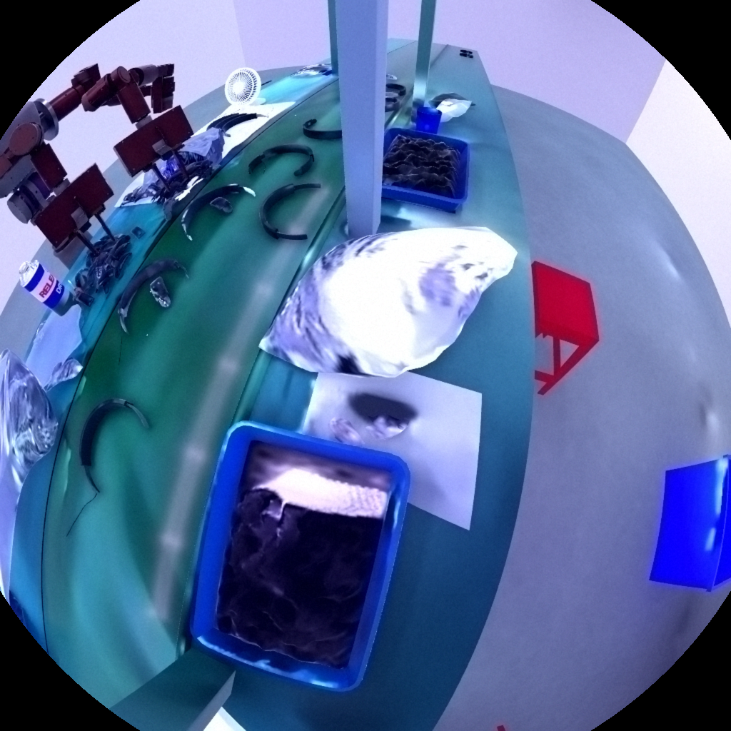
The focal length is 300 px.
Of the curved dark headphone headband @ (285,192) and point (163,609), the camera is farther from the curved dark headphone headband @ (285,192).
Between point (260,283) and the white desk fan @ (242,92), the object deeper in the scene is the white desk fan @ (242,92).
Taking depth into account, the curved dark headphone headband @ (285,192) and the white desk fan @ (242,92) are 87 centimeters apart.
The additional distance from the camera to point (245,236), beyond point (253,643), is 28 centimeters.
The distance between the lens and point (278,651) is 23 centimeters.
